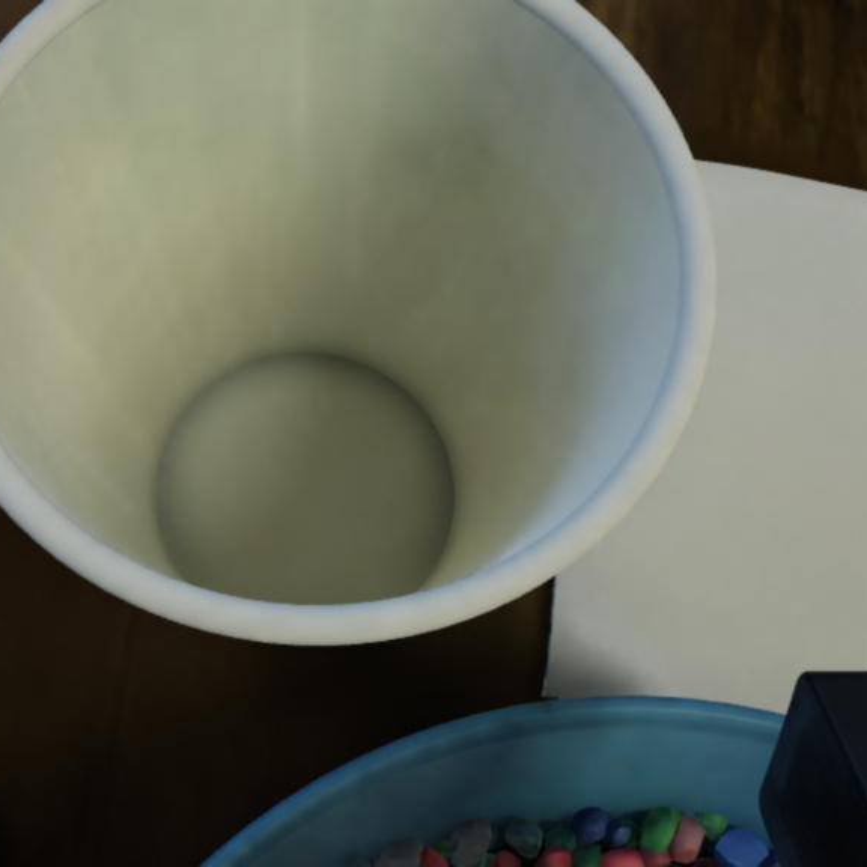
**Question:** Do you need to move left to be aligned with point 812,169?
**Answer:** nope

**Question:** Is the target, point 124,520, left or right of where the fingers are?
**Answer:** left

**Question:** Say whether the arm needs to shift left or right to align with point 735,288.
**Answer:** right

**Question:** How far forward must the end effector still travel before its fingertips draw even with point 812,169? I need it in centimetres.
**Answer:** 15.2

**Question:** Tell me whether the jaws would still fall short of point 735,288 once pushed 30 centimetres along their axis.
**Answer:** nope

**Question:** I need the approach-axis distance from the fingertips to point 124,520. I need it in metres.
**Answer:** 0.054

